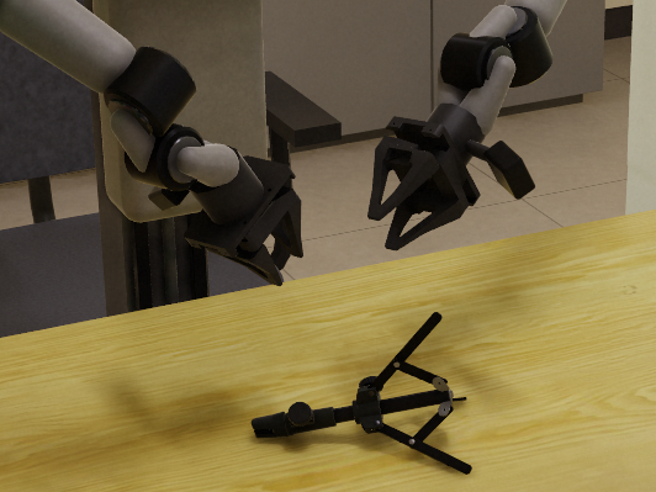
Prompt: Are the camera and the black tabletop tripod located at (280, 427) separated by more than 1 m?
Response: yes

Prompt: From this vantage point, how far off is the point at (627, 419)?
Response: The point at (627, 419) sits about 2.03 m away.

Prompt: I need the actual distance from the point at (524, 422) to the black tabletop tripod located at (280, 427), not the on-screen one.
Response: Around 0.23 m.

Prompt: Is the gap between the camera and the point at (36, 345) smaller than 1.1 m?
Response: no

